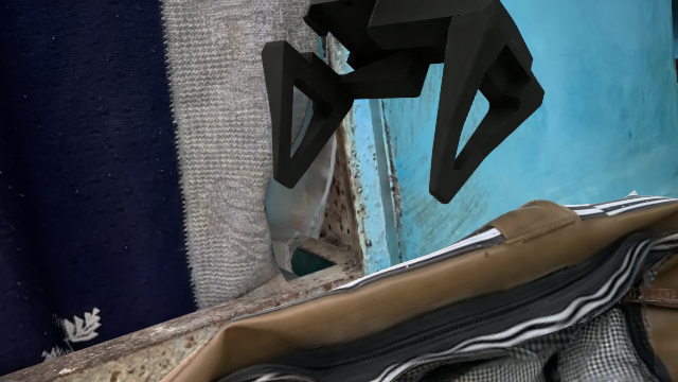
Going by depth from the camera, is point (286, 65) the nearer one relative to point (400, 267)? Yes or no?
no
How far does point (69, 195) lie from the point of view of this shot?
486 mm
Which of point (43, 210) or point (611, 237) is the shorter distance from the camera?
point (611, 237)
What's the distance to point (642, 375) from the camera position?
332 mm
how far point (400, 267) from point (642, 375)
146 mm
